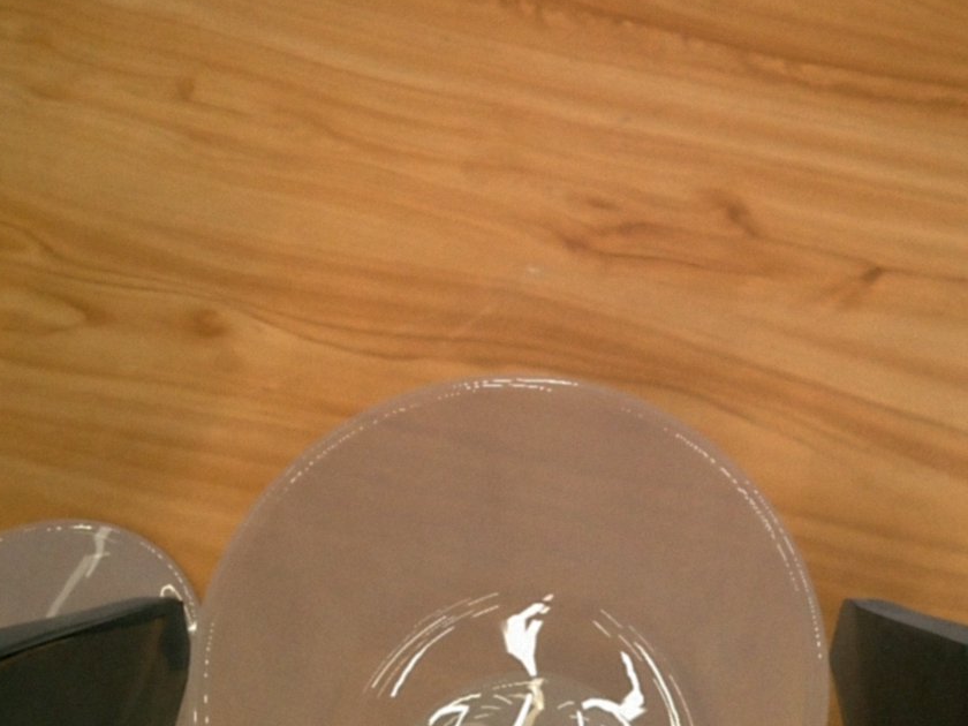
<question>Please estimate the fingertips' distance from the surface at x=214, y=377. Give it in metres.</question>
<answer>0.149 metres.</answer>
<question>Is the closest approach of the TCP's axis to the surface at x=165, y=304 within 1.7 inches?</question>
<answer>Nope.</answer>
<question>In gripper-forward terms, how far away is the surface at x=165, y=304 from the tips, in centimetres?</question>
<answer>13.6 centimetres.</answer>
